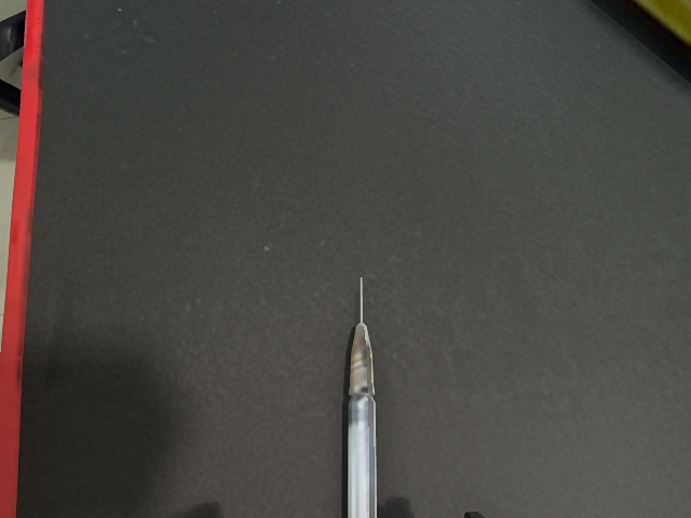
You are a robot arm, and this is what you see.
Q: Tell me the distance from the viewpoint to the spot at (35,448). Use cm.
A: About 14 centimetres from the camera.
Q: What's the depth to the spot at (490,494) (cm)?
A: I'd estimate 13 centimetres.
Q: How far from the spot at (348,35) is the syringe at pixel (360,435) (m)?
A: roughly 0.12 metres
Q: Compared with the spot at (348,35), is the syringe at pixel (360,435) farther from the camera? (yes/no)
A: No.
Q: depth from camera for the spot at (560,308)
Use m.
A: The camera is 0.15 metres from the spot at (560,308).
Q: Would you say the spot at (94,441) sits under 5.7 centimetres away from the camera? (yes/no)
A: No.
